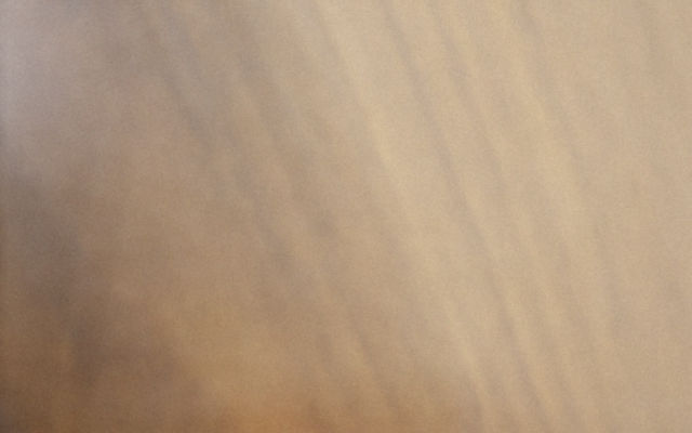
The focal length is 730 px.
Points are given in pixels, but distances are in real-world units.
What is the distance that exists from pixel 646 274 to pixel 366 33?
0.05 metres

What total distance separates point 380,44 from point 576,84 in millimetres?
29

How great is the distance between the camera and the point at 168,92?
0.09 m

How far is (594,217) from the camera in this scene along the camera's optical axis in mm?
101

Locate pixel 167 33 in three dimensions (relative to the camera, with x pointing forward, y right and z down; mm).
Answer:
(86, -21, -22)

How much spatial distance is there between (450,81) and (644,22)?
0.03m

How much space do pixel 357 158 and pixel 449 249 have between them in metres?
0.02

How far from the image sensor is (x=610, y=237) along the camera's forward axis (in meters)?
0.10

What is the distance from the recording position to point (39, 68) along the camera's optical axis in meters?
0.08

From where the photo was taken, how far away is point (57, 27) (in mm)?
83

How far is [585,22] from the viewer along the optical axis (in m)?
0.10

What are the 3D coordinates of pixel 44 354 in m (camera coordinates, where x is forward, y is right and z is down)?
(0.084, -0.035, 0.016)

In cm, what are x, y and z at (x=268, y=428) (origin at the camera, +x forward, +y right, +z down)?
(9.1, -1.0, 2.6)

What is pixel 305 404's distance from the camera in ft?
0.30

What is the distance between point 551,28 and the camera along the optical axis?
98 mm

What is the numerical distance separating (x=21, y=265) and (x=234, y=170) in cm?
2.7

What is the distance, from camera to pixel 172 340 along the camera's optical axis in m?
0.09

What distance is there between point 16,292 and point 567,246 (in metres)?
0.07
